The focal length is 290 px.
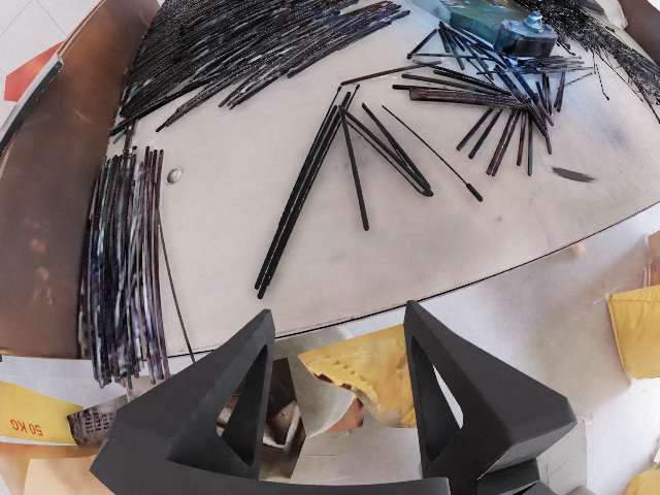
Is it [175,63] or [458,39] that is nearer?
[458,39]

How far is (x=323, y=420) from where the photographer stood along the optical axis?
1.127ft

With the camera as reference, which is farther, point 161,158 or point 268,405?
point 268,405

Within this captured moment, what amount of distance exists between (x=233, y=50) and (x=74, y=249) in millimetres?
258

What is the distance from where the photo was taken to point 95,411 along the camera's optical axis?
2.274ft

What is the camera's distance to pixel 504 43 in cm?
20.7

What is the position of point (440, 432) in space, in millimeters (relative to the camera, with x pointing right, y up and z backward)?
(39, -64, -79)

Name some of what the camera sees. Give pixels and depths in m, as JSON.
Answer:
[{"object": "thin dark rod", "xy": [114, 186], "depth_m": 0.213}, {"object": "black rod", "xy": [288, 230], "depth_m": 0.183}]

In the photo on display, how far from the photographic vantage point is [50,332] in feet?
0.42

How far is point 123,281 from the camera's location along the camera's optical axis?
0.19m

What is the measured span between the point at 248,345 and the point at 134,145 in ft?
0.88

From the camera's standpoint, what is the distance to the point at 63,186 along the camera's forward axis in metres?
0.17

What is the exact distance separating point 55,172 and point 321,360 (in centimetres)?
28.6

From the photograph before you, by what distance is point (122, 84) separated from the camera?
0.951 ft

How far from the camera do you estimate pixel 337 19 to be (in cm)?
25.6

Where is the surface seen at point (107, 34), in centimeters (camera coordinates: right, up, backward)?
(-32.8, 31.5, -24.3)

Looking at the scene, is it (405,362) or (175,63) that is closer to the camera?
(405,362)

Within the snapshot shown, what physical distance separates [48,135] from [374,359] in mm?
350
